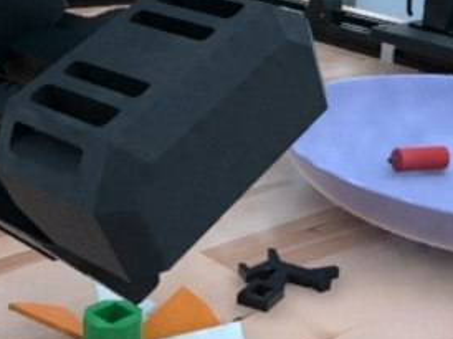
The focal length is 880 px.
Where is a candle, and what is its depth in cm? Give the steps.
Pixel: (399, 161)
Endpoints: (387, 160), (449, 157)
Size in pixels = sqrt((449 - 387)^2 + (160 - 157)^2) = 62 px
Actual size ≈ 3.7 cm
Distance from the camera = focal length * actual size / size in pixels = 880 * 3.7 / 62 = 52.5 cm
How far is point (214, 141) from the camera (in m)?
0.161
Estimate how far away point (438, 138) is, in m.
0.564
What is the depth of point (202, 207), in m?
0.164
